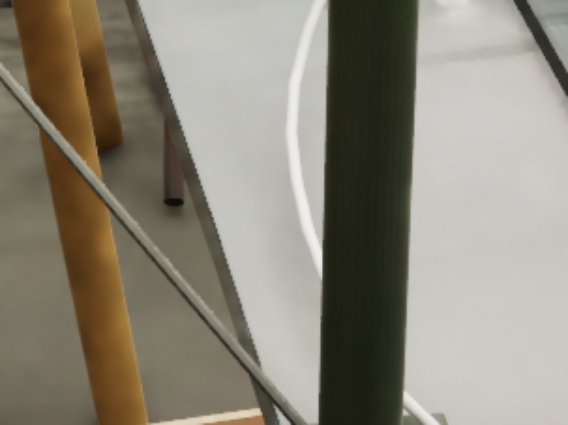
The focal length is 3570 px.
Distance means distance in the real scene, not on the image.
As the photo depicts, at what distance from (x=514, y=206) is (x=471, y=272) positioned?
4.9 centimetres

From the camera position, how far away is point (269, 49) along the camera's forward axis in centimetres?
145.2

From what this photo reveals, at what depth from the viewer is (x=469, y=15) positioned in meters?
1.478

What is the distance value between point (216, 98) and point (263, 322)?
0.529 ft

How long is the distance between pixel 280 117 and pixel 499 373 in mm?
192

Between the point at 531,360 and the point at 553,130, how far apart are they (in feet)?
0.527

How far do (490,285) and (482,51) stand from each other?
0.174 m

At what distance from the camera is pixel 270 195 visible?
1356 millimetres

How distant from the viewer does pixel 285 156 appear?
4.531 ft

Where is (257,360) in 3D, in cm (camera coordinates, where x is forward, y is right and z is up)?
(126.3, -0.9, -5.2)

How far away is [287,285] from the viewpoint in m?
1.304

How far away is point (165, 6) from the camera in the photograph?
4.863 feet

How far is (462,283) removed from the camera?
1306mm

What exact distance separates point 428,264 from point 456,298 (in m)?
0.024

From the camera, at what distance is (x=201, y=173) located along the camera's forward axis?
1370mm

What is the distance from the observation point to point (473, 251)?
1324mm

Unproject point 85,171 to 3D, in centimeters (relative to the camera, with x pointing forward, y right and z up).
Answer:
(123.7, -6.9, 1.4)

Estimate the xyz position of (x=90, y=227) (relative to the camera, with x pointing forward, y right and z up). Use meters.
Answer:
(2.493, -0.135, -0.011)
